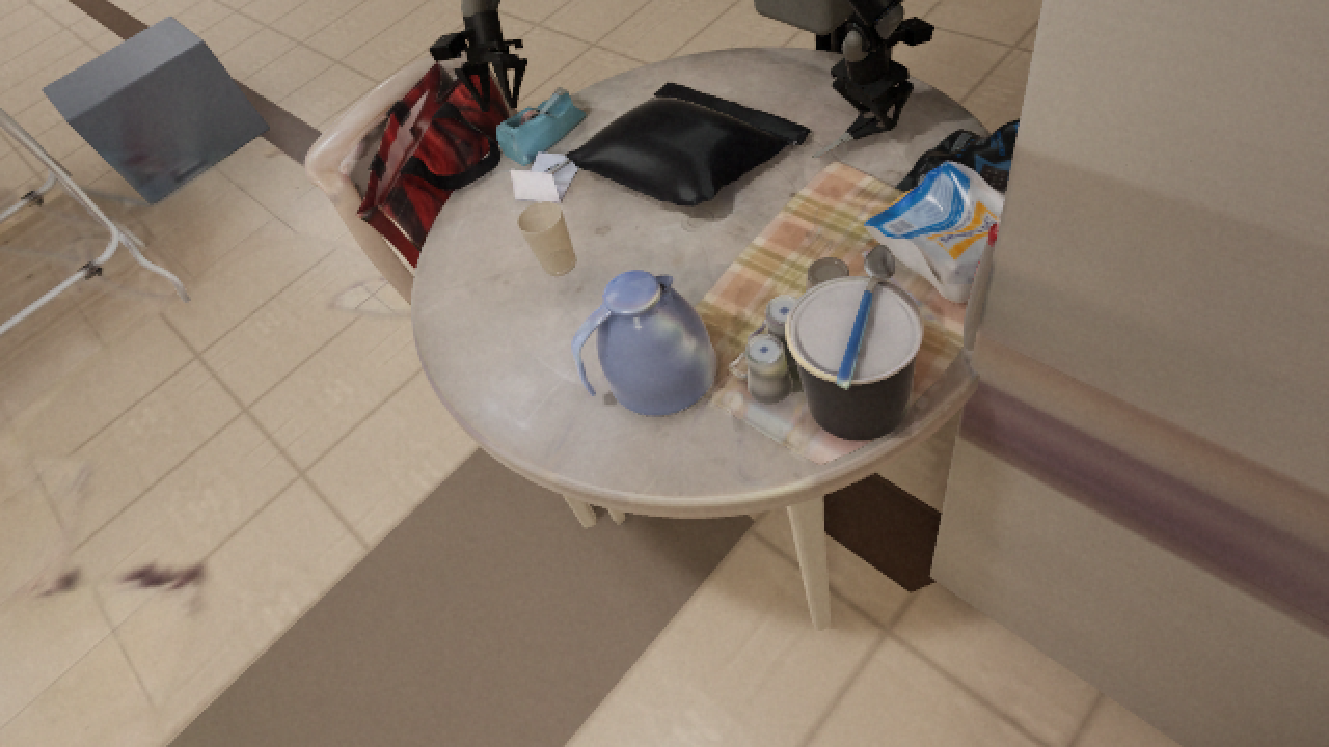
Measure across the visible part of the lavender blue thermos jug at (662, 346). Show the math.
True span ≈ 16.9 cm
Edge pixels: (583, 384), (705, 327)
Span in pixels = √((705 - 583)² + (384 - 327)²) = 135 px
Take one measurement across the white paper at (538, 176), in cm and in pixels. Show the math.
True span ≈ 10.4 cm
Edge pixels: (511, 175), (572, 179)
Span in pixels = √((572 - 511)² + (179 - 175)²) = 61 px
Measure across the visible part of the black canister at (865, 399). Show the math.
True span ≈ 11.9 cm
Edge pixels: (806, 402), (911, 398)
Span in pixels = √((911 - 806)² + (402 - 398)²) = 105 px
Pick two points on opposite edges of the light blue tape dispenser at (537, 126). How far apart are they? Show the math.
True span ≈ 15.6 cm
Edge pixels: (502, 152), (572, 102)
Span in pixels = √((572 - 502)² + (152 - 102)²) = 86 px
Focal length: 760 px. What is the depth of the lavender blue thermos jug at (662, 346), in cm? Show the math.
Depth = focal length × true span / span in pixels = 760 × 16.9 / 135 = 95.1 cm
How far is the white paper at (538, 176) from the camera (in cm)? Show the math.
Depth = focal length × true span / span in pixels = 760 × 10.4 / 61 = 129.6 cm
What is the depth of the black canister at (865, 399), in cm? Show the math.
Depth = focal length × true span / span in pixels = 760 × 11.9 / 105 = 86.1 cm
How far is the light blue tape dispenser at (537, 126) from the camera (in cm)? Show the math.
Depth = focal length × true span / span in pixels = 760 × 15.6 / 86 = 137.9 cm
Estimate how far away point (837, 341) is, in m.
0.825
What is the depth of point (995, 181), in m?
1.043
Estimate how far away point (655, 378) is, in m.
0.919
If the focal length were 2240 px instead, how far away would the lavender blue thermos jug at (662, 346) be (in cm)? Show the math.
Depth = focal length × true span / span in pixels = 2240 × 16.9 / 135 = 280.4 cm
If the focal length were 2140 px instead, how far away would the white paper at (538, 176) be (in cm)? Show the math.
Depth = focal length × true span / span in pixels = 2140 × 10.4 / 61 = 364.9 cm
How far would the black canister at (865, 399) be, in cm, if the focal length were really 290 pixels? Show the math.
Depth = focal length × true span / span in pixels = 290 × 11.9 / 105 = 32.9 cm
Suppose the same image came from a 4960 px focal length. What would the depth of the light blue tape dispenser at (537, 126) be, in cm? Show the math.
Depth = focal length × true span / span in pixels = 4960 × 15.6 / 86 = 899.7 cm
